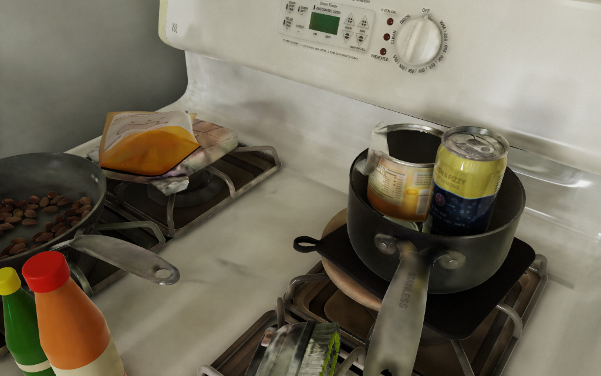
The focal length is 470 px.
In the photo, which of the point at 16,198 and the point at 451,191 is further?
the point at 16,198

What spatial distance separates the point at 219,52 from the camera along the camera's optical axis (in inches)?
29.21

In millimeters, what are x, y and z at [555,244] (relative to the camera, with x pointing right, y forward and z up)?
(310, 575, -69)

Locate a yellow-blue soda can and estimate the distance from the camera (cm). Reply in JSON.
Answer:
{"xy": [478, 153], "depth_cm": 37.8}

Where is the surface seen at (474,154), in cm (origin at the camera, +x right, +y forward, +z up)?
(13.8, 37.6, 2.7)

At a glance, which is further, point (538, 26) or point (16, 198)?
point (16, 198)

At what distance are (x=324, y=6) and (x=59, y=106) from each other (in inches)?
17.53

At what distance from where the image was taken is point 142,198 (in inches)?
27.58

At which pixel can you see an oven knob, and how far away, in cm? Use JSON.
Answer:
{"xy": [419, 36], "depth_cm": 53.5}

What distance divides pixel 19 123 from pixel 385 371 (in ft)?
2.049

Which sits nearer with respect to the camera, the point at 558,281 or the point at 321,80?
the point at 558,281

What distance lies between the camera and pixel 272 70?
693mm

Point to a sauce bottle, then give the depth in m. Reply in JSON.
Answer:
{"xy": [88, 348], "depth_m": 0.362}

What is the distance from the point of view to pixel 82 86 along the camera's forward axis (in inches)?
30.14

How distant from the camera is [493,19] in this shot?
0.506 m

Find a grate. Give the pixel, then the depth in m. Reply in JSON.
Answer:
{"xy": [253, 183], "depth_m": 0.684}

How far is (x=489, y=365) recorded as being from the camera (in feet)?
1.477

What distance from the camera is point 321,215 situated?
634mm

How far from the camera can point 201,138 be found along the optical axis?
700mm

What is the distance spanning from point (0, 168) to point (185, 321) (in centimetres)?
32.4

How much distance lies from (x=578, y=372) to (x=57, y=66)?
0.775 m
